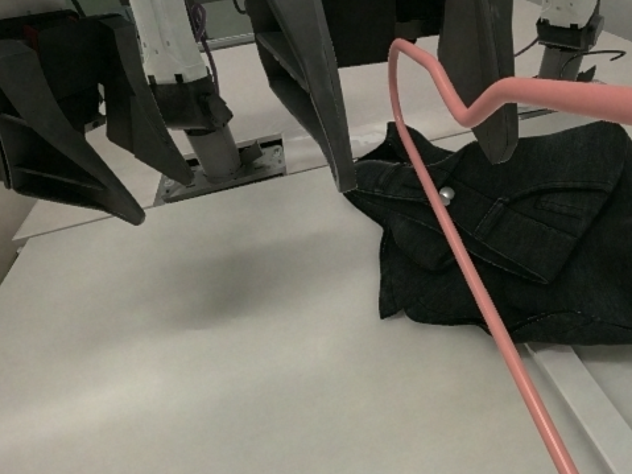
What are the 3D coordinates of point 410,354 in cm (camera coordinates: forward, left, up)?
(35.3, -9.5, -11.1)

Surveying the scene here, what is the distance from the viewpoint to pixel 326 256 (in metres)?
0.455

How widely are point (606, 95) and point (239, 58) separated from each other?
3.547 feet

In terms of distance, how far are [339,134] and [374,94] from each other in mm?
671

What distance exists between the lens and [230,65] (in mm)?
951

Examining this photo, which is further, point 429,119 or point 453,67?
point 429,119

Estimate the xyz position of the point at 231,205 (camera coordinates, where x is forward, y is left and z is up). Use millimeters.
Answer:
(559, 119, 51)

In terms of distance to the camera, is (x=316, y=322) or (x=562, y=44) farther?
(x=562, y=44)

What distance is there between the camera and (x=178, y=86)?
46.5 centimetres

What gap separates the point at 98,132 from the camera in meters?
0.795

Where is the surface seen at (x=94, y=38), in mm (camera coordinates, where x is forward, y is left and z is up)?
(250, 144, 133)

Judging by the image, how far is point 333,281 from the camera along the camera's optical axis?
428 millimetres

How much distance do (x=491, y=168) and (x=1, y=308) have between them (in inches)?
24.49

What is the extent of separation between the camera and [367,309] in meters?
0.395

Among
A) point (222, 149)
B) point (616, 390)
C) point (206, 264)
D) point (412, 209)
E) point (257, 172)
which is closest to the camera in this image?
point (616, 390)

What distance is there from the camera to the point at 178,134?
0.733 m

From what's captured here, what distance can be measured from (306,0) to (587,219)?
36.9 cm

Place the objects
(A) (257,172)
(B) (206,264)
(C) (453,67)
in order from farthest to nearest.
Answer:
1. (A) (257,172)
2. (B) (206,264)
3. (C) (453,67)

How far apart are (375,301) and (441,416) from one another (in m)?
0.125

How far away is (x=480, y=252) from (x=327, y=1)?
0.325 metres

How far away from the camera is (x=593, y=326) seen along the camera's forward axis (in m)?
0.272

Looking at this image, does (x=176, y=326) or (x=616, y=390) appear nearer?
(x=616, y=390)

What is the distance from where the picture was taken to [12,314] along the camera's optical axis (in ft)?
1.633
